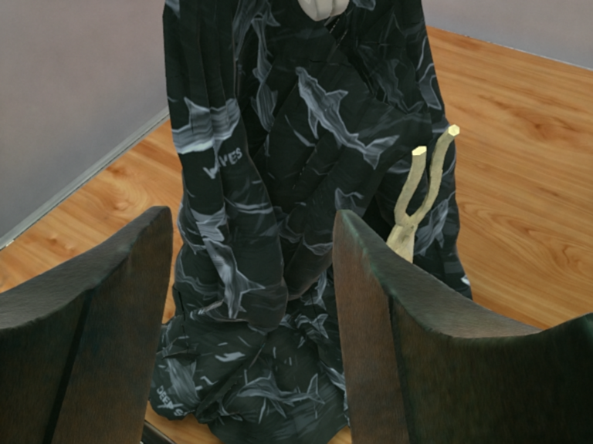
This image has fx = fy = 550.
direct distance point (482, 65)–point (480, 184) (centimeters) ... 24.6
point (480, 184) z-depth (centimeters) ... 63.3
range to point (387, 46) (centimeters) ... 30.4
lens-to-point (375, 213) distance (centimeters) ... 46.6
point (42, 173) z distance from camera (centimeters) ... 68.6
